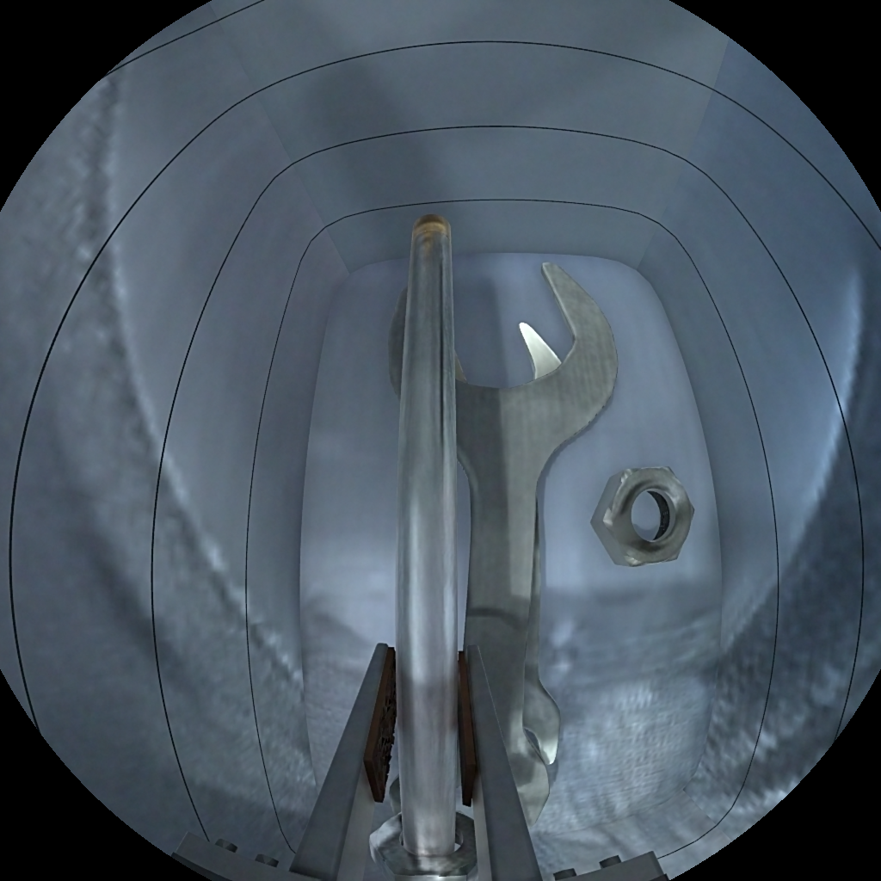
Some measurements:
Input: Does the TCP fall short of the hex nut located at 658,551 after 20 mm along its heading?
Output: Yes.
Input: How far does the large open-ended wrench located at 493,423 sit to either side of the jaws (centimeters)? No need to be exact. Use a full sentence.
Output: The left-right offset of the large open-ended wrench located at 493,423 with respect to the end effector is 3 cm right.
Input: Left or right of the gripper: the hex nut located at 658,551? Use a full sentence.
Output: Relative to my fingers, the hex nut located at 658,551 is on my right.
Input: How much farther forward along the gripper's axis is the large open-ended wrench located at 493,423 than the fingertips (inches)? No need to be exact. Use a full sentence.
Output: Ignoring sideways offset, the large open-ended wrench located at 493,423 is ahead of the fingertips along the gripper's pointing direction by 3 in.
